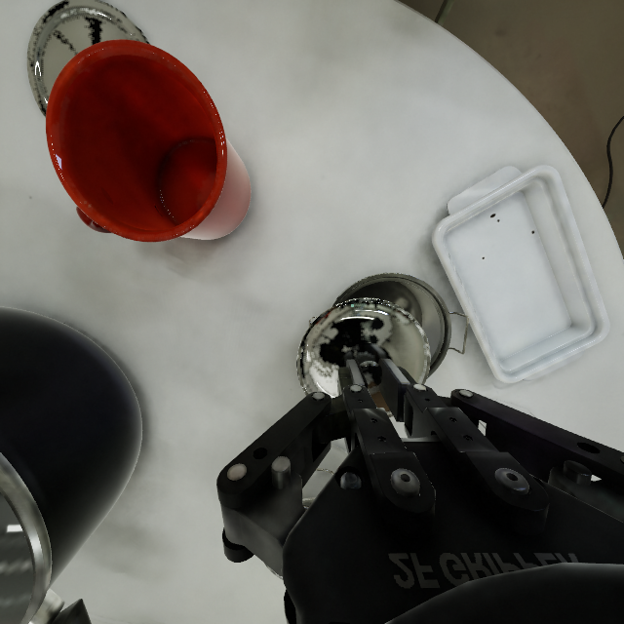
point-to-point distance the red mug at (160, 125)–the white rectangular kitchenware at (512, 232): 11 inches
more remote of the surface at (315, 308) and the surface at (418, 480): the surface at (315, 308)
Euclidean distance the surface at (418, 480) to the surface at (78, 2): 14 inches
less depth (the red mug at (160, 125) vs the white rectangular kitchenware at (512, 232)): the red mug
the surface at (389, 285) range from camera: 9 inches
camera-to-surface at (87, 555) distance: 12 inches
